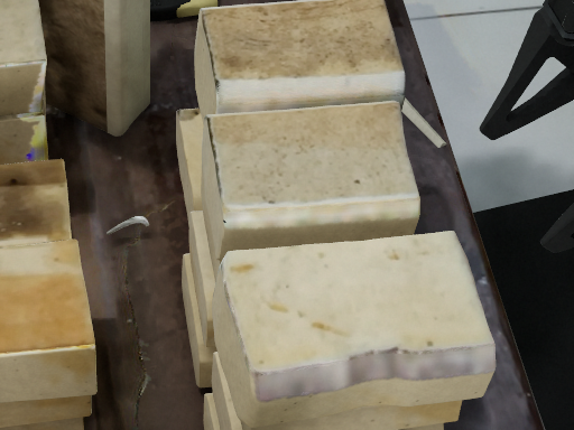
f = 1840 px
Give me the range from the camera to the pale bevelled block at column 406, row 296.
I'd estimate 1.095m.
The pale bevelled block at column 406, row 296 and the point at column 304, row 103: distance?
It comes to 0.178m.
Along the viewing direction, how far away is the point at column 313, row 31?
It's 1.237m away.
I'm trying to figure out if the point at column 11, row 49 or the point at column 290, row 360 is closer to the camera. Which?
The point at column 290, row 360 is in front.
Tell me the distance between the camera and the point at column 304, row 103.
Maybe 1.210m.
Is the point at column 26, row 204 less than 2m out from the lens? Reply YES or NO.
YES
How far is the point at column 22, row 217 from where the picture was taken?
1.182m from the camera.
